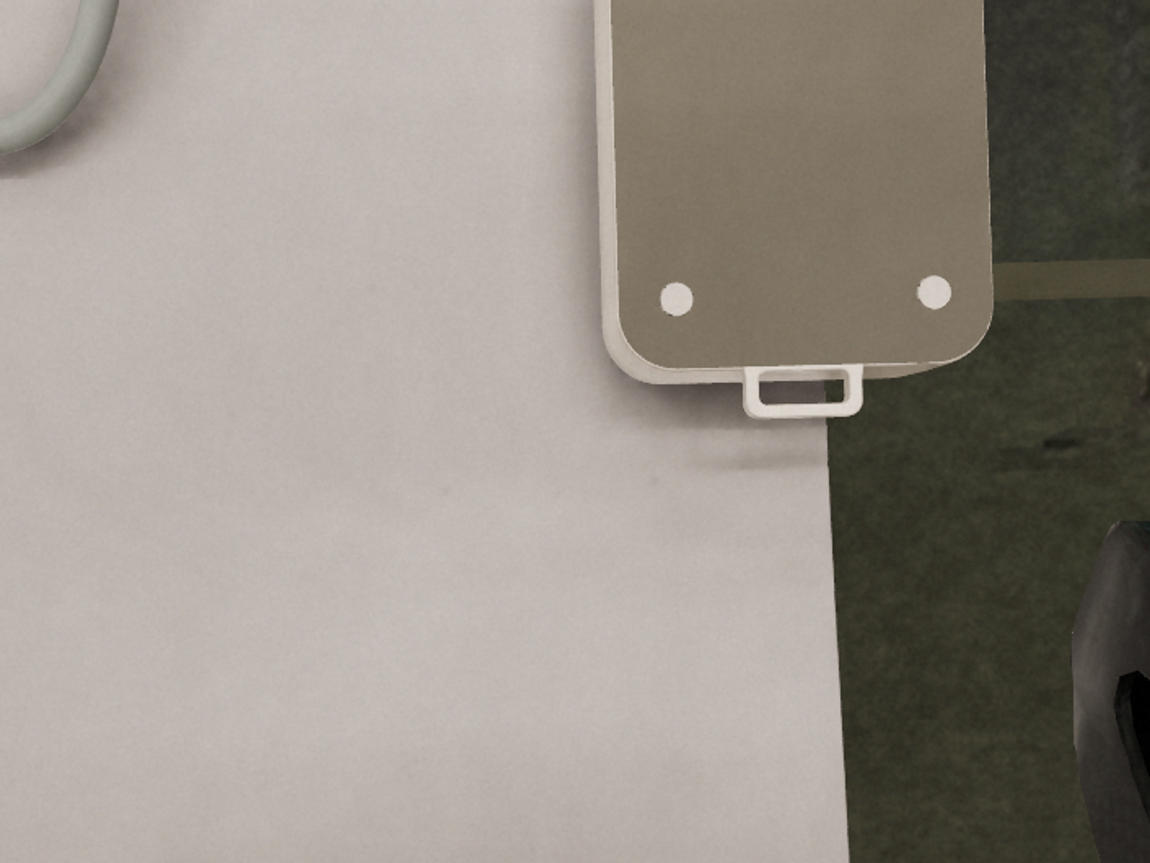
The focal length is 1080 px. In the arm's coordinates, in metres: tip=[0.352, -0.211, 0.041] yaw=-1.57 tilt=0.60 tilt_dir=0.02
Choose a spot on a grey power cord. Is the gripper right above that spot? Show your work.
Grey power cord: at (61, 96)
Spot straight below the gripper: (527, 530)
Offset right in the image ≈ -0.093 m
Offset up in the image ≈ 0.087 m
Image right, in the arm's axes = (cos(yaw), sin(yaw)) = (cos(-1.57), sin(-1.57)) = (0.001, -1.000)
Image up, in the arm's axes = (-sin(yaw), cos(yaw)) = (1.000, 0.001)
Move = offset right × image right + offset up × image up = -0.093 × (0.001, -1.000) + 0.087 × (1.000, 0.001) = (0.087, 0.093) m
New position = tip + move = (0.352, -0.211) + (0.087, 0.093) = (0.439, -0.118) m
Length of the move = √(0.087² + 0.093²) = 0.127 m
Lined up (within 0.02 m)? 0.127 ≥ 0.02, so no
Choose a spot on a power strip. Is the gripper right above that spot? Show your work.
Power strip: at (864, 166)
Spot straight below the gripper: (527, 530)
Offset right in the image ≈ 0.062 m
Offset up in the image ≈ 0.068 m
Image right, in the arm's axes = (cos(yaw), sin(yaw)) = (cos(-1.57), sin(-1.57)) = (0.001, -1.000)
Image up, in the arm's axes = (-sin(yaw), cos(yaw)) = (1.000, 0.001)
Move = offset right × image right + offset up × image up = 0.062 × (0.001, -1.000) + 0.068 × (1.000, 0.001) = (0.068, -0.062) m
New position = tip + move = (0.352, -0.211) + (0.068, -0.062) = (0.420, -0.273) m
Length of the move = √(0.068² + (-0.062)²) = 0.092 m
Lined up (within 0.02 m)? 0.092 ≥ 0.02, so no
